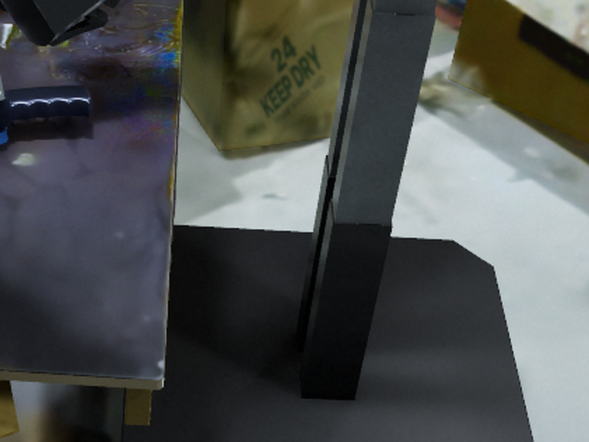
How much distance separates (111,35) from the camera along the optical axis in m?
1.76

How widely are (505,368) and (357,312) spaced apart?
1.098ft

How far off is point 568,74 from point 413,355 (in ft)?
3.45

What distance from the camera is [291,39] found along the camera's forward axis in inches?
104.57

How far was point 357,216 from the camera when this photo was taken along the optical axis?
1.78m

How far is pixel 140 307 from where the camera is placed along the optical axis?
139.3cm

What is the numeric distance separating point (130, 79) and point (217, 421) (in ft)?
1.81

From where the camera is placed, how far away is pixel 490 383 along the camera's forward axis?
2.08m

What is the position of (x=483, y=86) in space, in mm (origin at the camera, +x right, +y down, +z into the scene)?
(426, -305, 3067)

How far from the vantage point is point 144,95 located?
1.67 meters

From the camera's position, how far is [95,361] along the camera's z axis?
1.33 metres

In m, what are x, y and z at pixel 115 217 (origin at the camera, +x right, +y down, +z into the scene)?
(-0.198, -0.004, 1.492)

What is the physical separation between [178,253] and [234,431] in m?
0.38

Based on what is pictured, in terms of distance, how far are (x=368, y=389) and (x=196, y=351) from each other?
0.27m

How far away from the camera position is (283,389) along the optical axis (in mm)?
2022

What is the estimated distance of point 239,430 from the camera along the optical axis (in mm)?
1954

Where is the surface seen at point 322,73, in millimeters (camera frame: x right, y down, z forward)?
(57, -300, 2751)

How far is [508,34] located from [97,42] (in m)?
1.43
